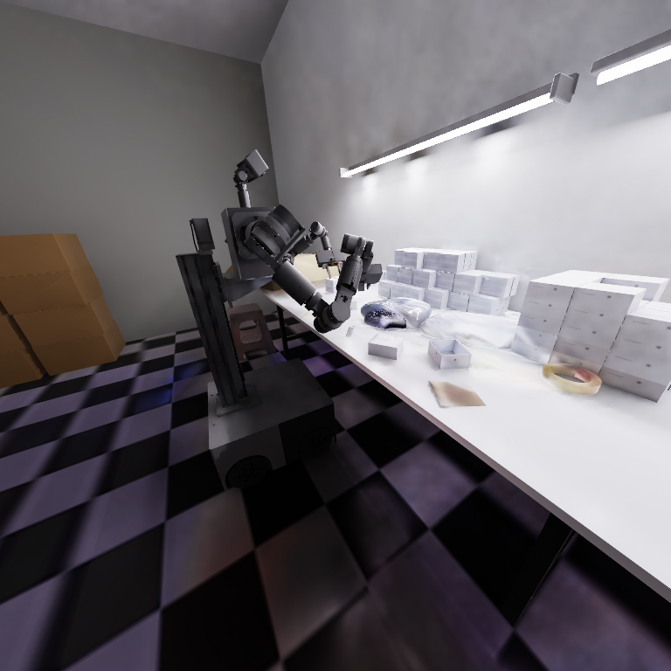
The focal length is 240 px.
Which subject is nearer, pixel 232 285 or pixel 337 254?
pixel 232 285

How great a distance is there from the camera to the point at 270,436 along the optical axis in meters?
1.102

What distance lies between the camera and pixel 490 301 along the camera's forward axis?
38.65 inches

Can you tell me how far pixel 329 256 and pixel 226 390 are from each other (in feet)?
2.946

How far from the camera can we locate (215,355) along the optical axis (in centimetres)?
109.2

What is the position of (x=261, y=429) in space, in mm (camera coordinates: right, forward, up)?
(-328, 1074, -417)

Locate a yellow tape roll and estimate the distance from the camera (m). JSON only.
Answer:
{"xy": [584, 388], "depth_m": 0.550}

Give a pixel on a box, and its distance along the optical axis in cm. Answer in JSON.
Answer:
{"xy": [611, 302], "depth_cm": 54.3}

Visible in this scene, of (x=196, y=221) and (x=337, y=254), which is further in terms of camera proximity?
(x=337, y=254)

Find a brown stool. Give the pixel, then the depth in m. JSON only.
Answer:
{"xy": [246, 310], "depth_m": 2.282}

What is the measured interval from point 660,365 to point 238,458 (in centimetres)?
133.0

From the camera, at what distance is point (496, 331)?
0.791m

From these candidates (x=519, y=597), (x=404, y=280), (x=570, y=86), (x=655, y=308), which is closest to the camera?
(x=655, y=308)

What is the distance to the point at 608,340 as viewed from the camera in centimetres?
56.2

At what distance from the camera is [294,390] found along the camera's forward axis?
1.316m

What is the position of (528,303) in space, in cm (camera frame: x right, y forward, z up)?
(54.3, 68.1, 9.0)

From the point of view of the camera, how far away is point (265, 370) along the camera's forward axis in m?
1.530

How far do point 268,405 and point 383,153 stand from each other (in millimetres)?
1599

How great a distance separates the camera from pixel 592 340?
23.04 inches

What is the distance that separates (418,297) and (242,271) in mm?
810
